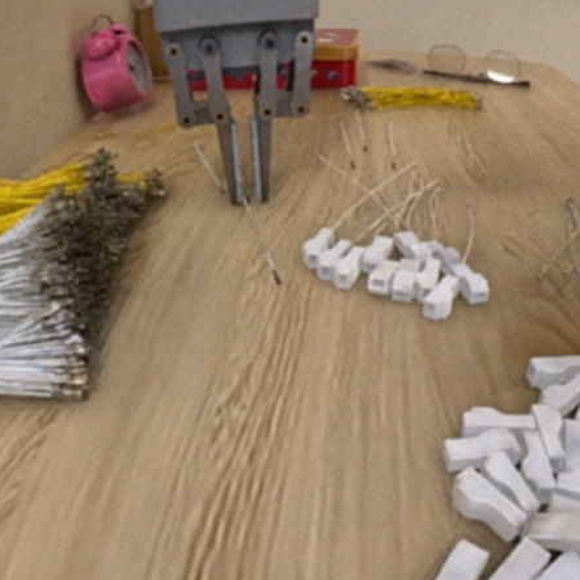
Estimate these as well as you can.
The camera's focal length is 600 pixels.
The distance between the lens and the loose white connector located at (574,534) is 0.15 metres.
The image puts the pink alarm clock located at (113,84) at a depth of 0.59 metres.
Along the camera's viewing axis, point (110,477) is 0.20 metres out.
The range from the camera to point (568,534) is 0.16 metres.
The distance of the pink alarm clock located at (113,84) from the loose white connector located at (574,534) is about 0.59 metres.
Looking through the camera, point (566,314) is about 0.28 metres away.
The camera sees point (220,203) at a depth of 0.40 metres.
